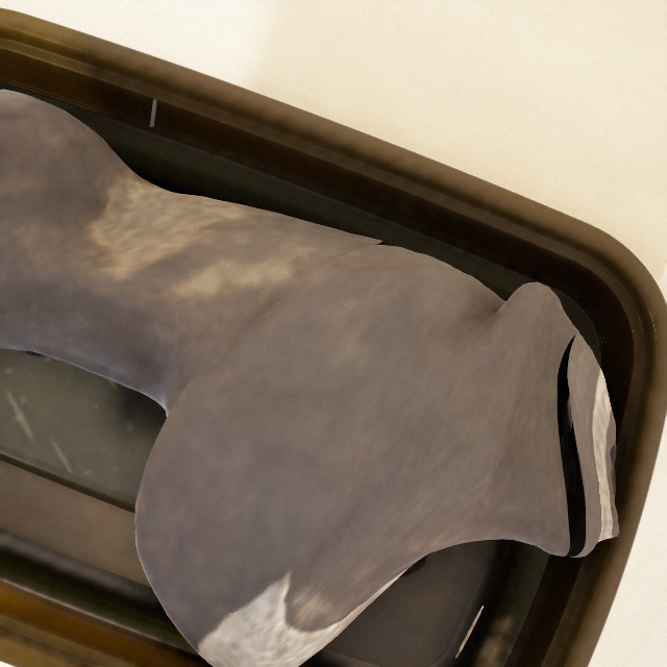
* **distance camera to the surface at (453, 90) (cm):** 37.0
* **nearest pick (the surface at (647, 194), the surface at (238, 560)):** surface at (238, 560)
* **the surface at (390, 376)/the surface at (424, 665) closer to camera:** surface at (390, 376)
